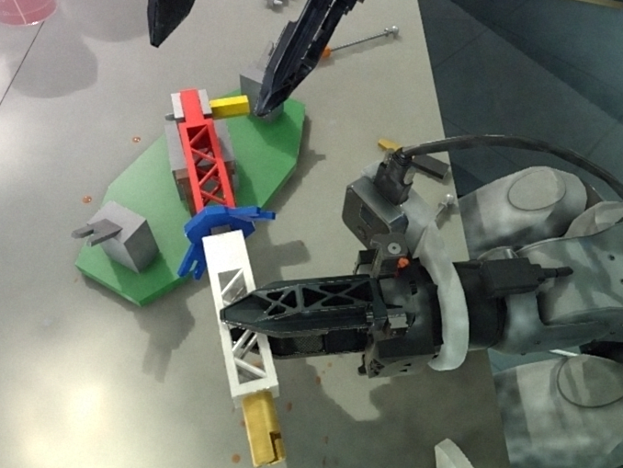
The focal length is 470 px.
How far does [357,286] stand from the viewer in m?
0.232

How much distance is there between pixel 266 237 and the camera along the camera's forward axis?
36.4 centimetres

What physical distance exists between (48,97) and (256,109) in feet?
0.916

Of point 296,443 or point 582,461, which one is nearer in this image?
point 296,443

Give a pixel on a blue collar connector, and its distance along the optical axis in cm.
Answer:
[220,216], 26.3 cm

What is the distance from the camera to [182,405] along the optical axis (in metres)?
0.295

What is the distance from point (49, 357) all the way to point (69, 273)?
2.39 inches

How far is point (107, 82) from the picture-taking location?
44.8 cm

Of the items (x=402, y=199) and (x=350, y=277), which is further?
(x=402, y=199)

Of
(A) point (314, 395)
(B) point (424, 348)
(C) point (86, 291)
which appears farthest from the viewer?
(C) point (86, 291)

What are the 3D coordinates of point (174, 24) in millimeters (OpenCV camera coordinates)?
(-84, -128, 289)

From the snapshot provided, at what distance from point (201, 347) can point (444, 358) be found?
0.161 meters

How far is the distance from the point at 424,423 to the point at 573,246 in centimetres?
14.0

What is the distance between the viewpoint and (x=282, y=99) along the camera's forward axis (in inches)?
10.36

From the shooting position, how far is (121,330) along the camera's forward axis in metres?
0.318

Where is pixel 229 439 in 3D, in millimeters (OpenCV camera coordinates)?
(-49, 124, 285)

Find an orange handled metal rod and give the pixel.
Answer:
[326, 51]

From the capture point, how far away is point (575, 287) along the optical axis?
0.237 metres

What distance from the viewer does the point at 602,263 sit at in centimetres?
24.4
